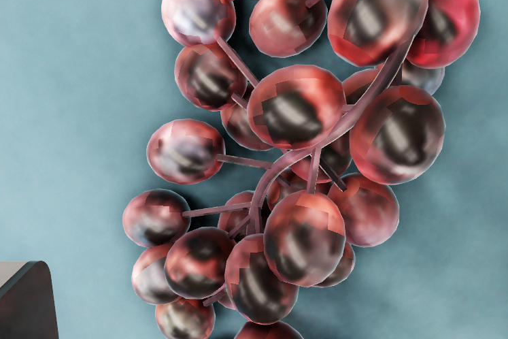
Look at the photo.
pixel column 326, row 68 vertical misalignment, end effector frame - Up by 41 mm.
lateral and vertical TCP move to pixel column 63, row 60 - Left by 54 mm, up by 43 mm.
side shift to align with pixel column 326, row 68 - Right by 13 mm.
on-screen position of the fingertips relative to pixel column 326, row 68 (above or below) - Below.
